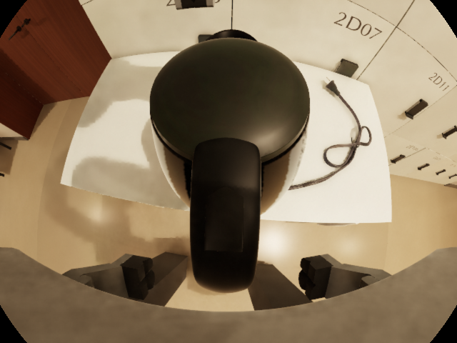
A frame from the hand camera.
Where do I need to move, side to side and up and down, to be pointing at the spot at (178, 145)?
(A) left by 0.026 meters, up by 0.067 meters
(B) left by 0.026 meters, down by 0.067 meters
(C) right by 0.026 meters, up by 0.067 meters
(D) right by 0.026 meters, down by 0.067 meters
A

From the TCP, which is closer: the spot at (320, 205) or the spot at (93, 148)?
(A) the spot at (93, 148)
(B) the spot at (320, 205)
B

Robot, how far forward along the approach axis is the spot at (178, 145) from your fingertips?
0.011 meters

